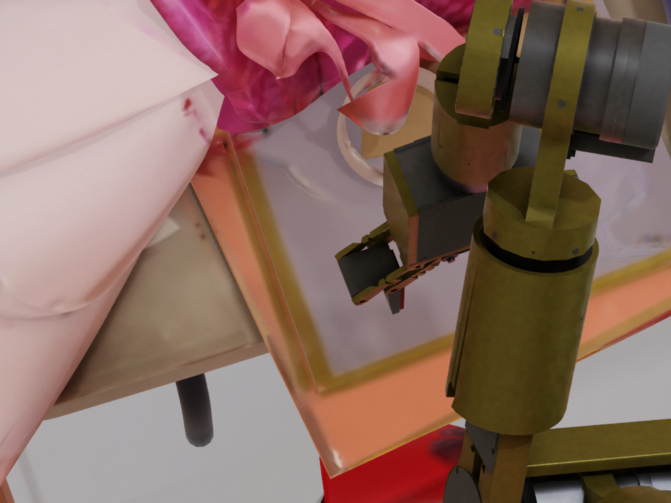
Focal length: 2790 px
As seen in the photo, which lies farther from the camera: the point at (466, 226) or the point at (602, 12)? Answer in JSON.
Answer: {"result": "point at (602, 12)"}
Are the camera and the tape roll at pixel (352, 153) separated by more than 4 metres? Answer in JSON.
Answer: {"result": false}
Quick one: depth of the point at (241, 281) (m)? Answer in JSON.
Answer: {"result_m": 1.87}
The point at (471, 132) or the point at (4, 153): which one is nearer the camera? Answer in JSON.
Answer: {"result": "point at (471, 132)"}
What's the depth to the point at (158, 99) (m)? Answer in JSON.
Answer: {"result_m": 1.79}
Estimate depth: the point at (300, 293). [m] Answer in JSON.
Answer: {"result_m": 1.86}
If you measured straight from the tape roll at pixel (352, 153) to the point at (602, 12) with a ruler, what would you get (m)? Answer in JSON.
Answer: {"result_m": 0.21}
